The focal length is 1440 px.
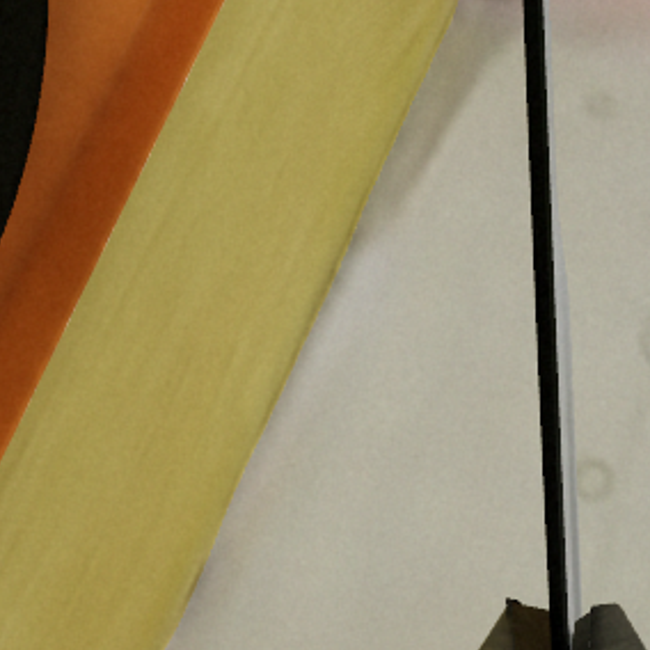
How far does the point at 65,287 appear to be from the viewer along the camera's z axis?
32.2 centimetres

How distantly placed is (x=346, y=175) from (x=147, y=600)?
15.4cm

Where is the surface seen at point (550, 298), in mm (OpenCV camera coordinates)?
(17, -2, 105)

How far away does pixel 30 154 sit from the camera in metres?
0.318

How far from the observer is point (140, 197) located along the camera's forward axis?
368mm

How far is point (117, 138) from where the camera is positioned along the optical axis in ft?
1.100

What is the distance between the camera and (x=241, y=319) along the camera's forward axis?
43.4cm

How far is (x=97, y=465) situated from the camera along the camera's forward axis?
377 millimetres

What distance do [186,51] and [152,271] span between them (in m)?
0.063

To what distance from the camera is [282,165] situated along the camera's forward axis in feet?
1.431

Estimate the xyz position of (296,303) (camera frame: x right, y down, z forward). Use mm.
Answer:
(-9, -7, 467)

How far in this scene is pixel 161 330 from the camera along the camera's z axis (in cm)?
39.2

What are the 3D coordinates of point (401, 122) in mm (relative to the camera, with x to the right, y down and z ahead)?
(28, -72, 515)

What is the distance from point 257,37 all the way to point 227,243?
5.8 cm

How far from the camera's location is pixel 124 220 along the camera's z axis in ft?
1.192

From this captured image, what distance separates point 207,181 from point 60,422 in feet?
0.263
